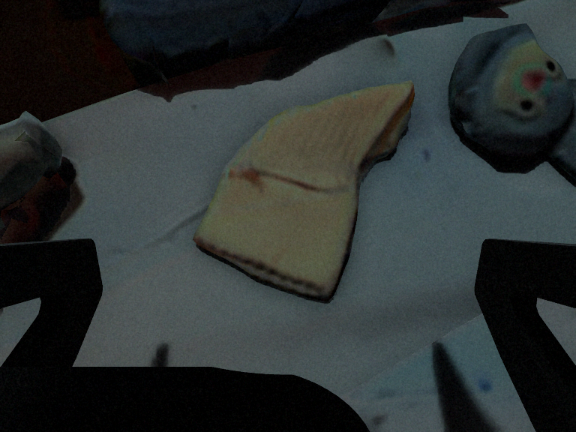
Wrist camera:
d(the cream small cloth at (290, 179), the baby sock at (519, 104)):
94 mm
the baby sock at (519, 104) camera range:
163 mm
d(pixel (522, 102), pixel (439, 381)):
110 mm
